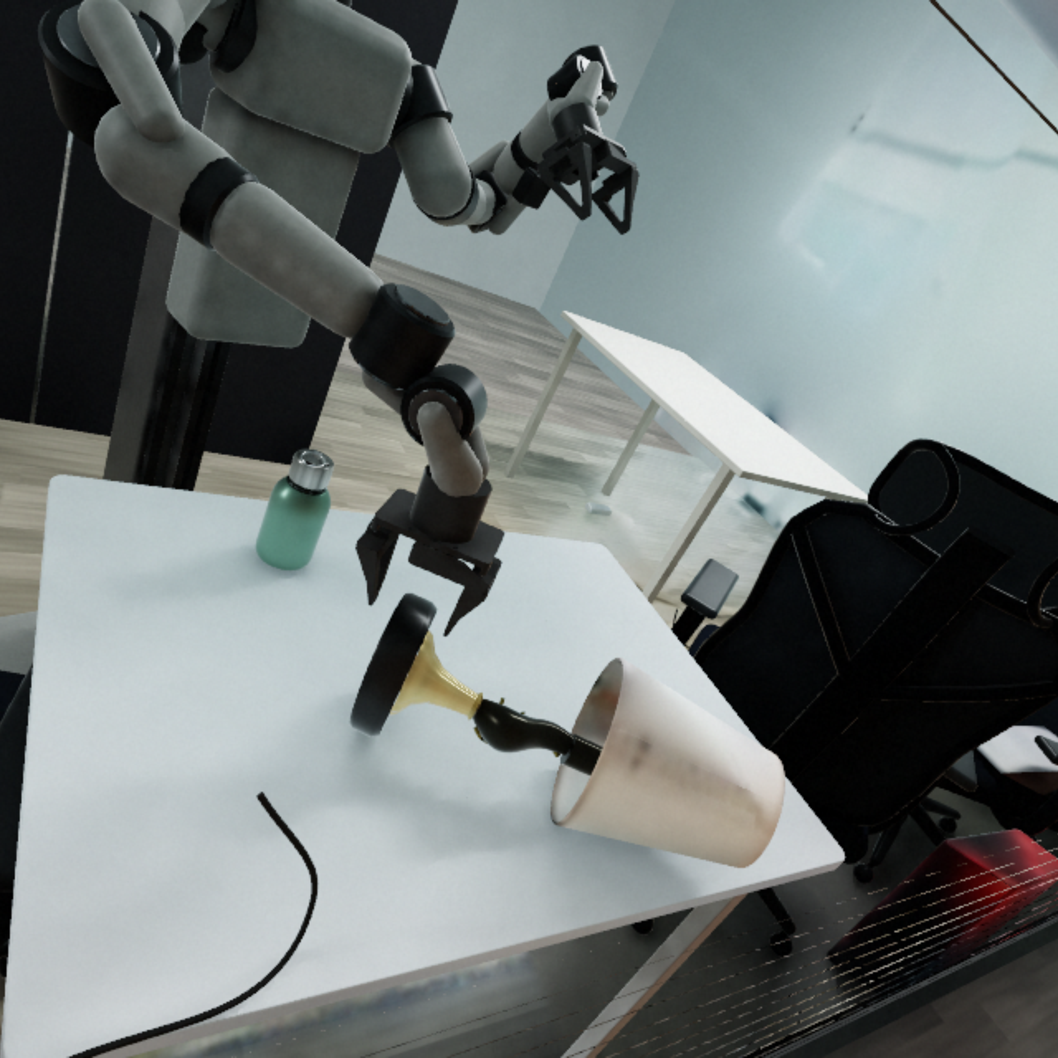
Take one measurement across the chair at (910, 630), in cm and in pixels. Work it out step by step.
Actual size ≈ 48.4 cm
Endpoints: (790, 518), (1013, 726)
Size in the image = √((1013 - 790)² + (726 - 518)²) = 305 px
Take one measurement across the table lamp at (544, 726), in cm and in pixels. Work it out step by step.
Actual size ≈ 38.3 cm
Endpoints: (367, 667), (783, 806)
Size in the image = √((783 - 367)² + (806 - 667)²) = 439 px
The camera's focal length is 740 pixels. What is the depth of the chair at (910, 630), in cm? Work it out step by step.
Distance = focal length · actual size / size in the image = 740 · 48.4 / 305 = 117.4 cm
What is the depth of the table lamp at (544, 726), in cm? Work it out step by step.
Distance = focal length · actual size / size in the image = 740 · 38.3 / 439 = 64.6 cm
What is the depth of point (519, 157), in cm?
112.5
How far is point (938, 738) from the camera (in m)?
1.277
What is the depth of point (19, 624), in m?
1.318
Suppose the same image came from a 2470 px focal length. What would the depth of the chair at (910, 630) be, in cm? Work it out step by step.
Distance = focal length · actual size / size in the image = 2470 · 48.4 / 305 = 392.0 cm
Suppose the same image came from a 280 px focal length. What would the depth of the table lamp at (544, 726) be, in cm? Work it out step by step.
Distance = focal length · actual size / size in the image = 280 · 38.3 / 439 = 24.4 cm
